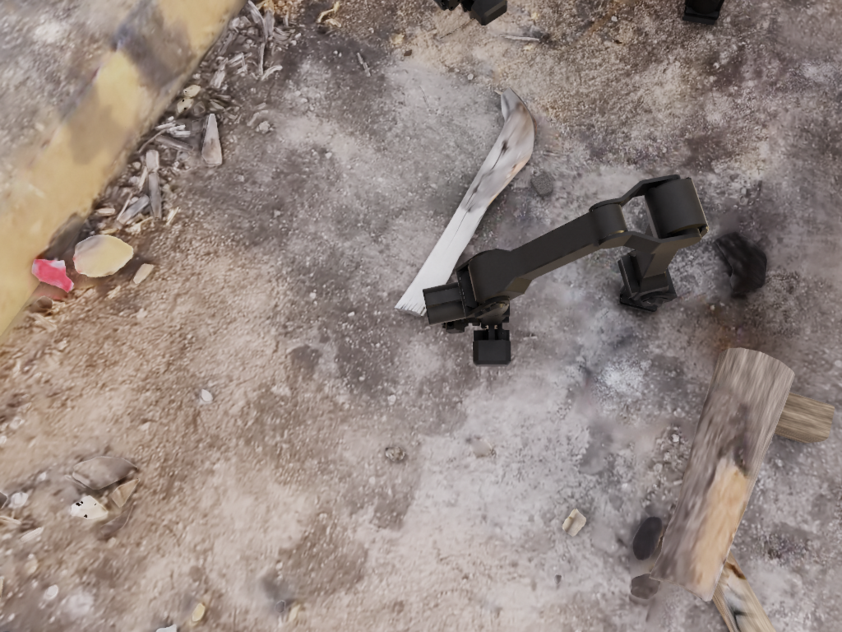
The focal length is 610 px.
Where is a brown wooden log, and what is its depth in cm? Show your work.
Pixel: (707, 519)
Edge pixels: (680, 587), (761, 352)
Apparent size = √((761 - 680)² + (587 - 352)²) = 249 px
True size ≈ 36.0 cm
Depth = focal length · true size / apparent size = 610 · 36.0 / 249 = 88.2 cm
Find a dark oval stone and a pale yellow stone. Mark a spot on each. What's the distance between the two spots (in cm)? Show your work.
Dark oval stone: at (642, 549), depth ≈ 96.5 cm
Pale yellow stone: at (106, 250), depth ≈ 119.3 cm
Difference across the image ≈ 109.1 cm
Depth difference = 119.3 - 96.5 = 22.8 cm
Straight-line distance = √(difference across the image² + depth difference²) = √(109.1² + 22.8²) = 111.5 cm
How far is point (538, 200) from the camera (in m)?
1.17
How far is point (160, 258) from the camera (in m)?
1.23
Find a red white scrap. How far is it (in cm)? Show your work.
Pixel: (57, 273)
Edge pixels: (32, 262), (68, 277)
Apparent size = √((68 - 32)² + (277 - 262)²) = 39 px
True size ≈ 7.6 cm
Depth = focal length · true size / apparent size = 610 · 7.6 / 39 = 118.9 cm
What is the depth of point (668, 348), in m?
1.08
